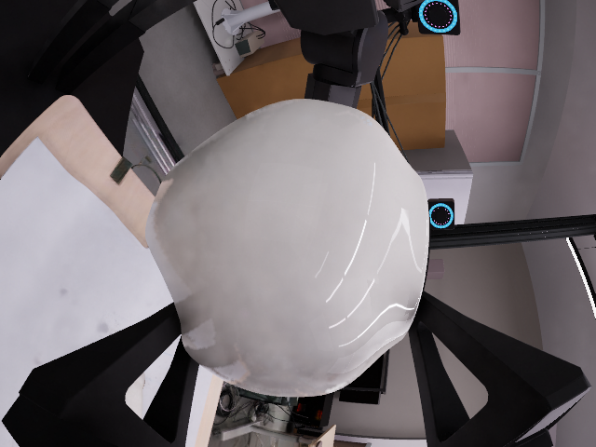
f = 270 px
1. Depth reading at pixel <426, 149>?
Measured from the camera, pixel <426, 149> is 168.8 cm away.
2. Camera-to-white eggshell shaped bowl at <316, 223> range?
Seen from the camera, the white eggshell shaped bowl at <316, 223> lies at a depth of 6.2 cm.
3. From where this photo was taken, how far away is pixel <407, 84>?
Measured from the camera, pixel <407, 84> is 135.7 cm away.
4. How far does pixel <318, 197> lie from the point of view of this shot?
In this image, the depth of pixel <318, 197> is roughly 6.4 cm.
